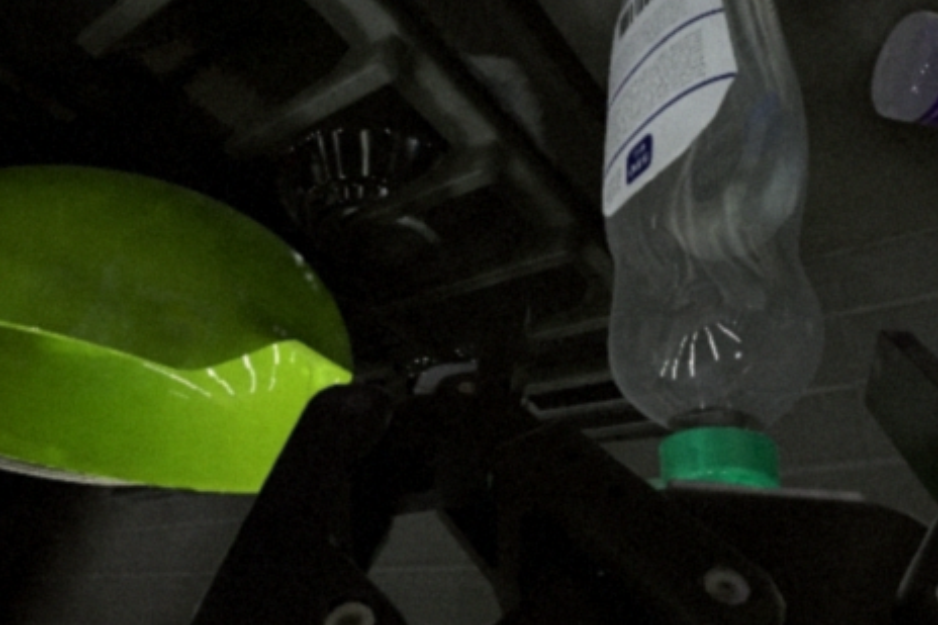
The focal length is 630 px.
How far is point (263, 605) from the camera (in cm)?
6.9
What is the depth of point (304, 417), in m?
0.102
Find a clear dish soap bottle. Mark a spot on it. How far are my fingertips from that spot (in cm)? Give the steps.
Where the fingertips would meet: pixel (689, 331), depth ~ 17.1 cm
Clear dish soap bottle: pixel (714, 185), depth ~ 18.3 cm
Forward = object depth - fingertip depth = 18.3 - 17.1 = 1.2 cm
Right of the fingertips ~ 1.0 cm
Down from the fingertips ~ -4.0 cm
Total distance = sqrt(forward**2 + right**2 + down**2) = sqrt(1.2**2 + 1.0**2 + (-4.0)**2) = 4.3 cm
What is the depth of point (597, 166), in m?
0.307
